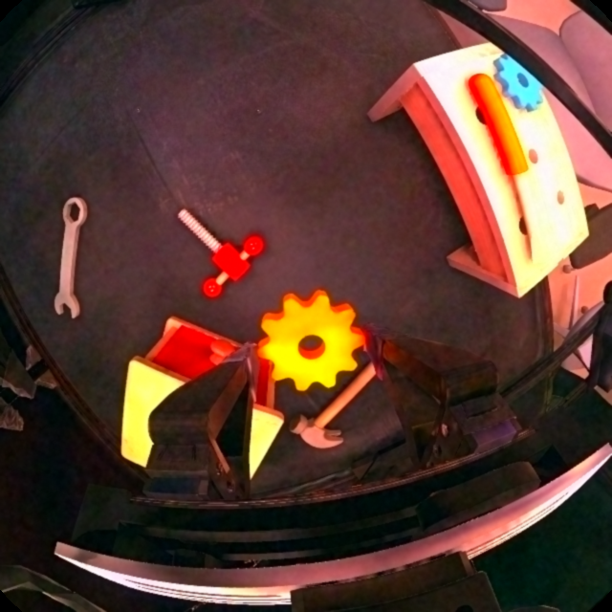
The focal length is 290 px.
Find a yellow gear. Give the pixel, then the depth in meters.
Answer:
(337,331), 0.139 meters

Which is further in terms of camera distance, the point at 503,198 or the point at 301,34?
the point at 301,34

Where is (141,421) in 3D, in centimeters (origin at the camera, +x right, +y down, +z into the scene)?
(-16.4, 11.4, 23.8)

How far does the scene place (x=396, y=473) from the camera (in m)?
0.376

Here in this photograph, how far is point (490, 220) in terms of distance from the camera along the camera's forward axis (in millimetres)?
188

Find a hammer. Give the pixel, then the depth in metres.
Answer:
(316, 427), 0.356 metres

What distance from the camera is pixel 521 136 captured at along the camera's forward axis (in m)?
0.157

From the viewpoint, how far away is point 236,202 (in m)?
0.285

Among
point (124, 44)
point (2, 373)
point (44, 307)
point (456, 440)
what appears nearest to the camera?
point (456, 440)

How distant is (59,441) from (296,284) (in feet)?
1.390

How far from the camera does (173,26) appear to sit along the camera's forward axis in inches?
7.94

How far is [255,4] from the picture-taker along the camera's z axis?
20.2cm

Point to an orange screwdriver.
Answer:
[485,94]

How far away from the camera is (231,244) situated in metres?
0.299

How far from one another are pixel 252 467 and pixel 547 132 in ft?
1.406

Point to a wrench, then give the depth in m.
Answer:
[70, 264], 0.278 m

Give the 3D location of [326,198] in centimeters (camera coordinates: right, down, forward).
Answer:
(2.2, -11.4, 29.0)

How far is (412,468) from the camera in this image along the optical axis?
36.5cm

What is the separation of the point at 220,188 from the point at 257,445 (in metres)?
0.263

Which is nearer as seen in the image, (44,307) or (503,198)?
(503,198)

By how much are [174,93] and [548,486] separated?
392mm
